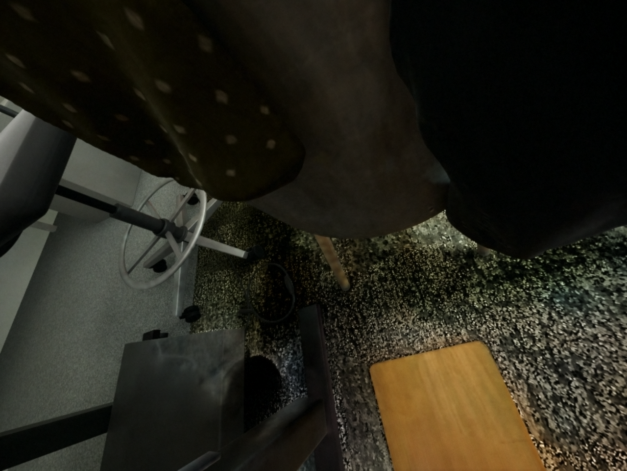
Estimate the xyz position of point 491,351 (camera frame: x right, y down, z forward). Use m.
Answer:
(0.457, 0.298, 0.572)

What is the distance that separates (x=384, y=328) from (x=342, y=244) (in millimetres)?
317

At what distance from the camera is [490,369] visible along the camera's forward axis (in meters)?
0.546

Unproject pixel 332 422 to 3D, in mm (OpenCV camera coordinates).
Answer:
(51, 505, 601)

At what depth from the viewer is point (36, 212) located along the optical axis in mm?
440

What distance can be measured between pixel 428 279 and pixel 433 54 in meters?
0.733

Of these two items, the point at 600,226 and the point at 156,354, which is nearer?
the point at 600,226

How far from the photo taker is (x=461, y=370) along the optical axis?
1.861 feet

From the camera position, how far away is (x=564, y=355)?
20.37 inches

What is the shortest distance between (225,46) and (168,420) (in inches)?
37.92

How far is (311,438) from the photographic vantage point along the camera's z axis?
1.657ft

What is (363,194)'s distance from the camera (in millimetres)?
214

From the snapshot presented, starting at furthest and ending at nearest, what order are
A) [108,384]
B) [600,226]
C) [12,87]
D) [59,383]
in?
[59,383]
[108,384]
[600,226]
[12,87]

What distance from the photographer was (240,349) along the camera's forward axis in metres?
0.742

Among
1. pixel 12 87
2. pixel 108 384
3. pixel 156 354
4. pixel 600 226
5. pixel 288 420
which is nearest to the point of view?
pixel 12 87

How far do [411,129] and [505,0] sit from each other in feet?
0.381

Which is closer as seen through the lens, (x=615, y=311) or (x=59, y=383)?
(x=615, y=311)

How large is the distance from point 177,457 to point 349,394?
52.0cm

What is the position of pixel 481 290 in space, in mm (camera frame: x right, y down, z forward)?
(470, 153, 622)

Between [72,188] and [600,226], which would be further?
[72,188]

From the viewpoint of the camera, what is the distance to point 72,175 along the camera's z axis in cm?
136.1

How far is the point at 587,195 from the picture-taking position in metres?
0.078

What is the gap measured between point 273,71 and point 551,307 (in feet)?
2.628
